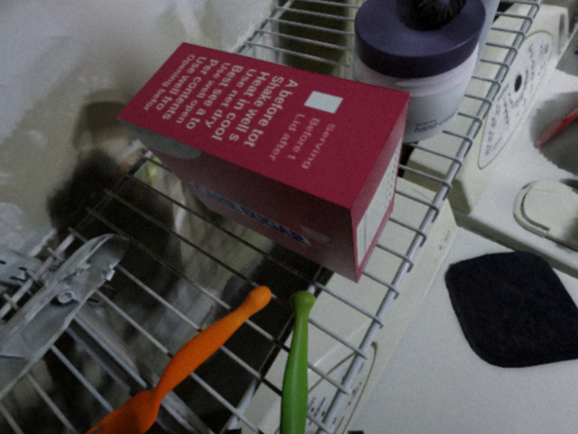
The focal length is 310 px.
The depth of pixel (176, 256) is 509 mm.
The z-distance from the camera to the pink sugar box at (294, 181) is 132 mm.
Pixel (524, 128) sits 603 mm from the camera.
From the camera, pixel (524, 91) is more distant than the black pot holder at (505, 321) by 120 mm.
